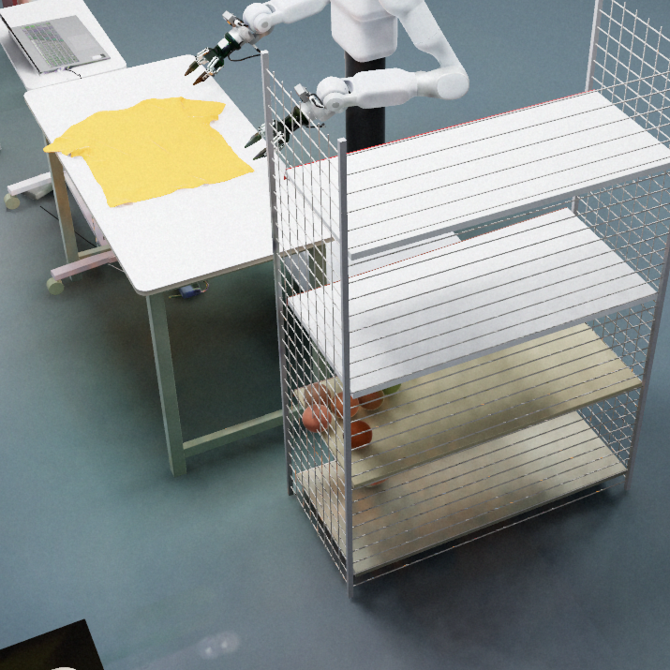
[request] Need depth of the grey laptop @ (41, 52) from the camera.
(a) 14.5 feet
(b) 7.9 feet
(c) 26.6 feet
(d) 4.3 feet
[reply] a
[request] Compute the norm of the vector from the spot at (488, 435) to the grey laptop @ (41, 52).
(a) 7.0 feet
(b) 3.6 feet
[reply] a
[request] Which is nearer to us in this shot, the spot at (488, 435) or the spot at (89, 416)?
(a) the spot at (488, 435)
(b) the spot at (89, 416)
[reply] a
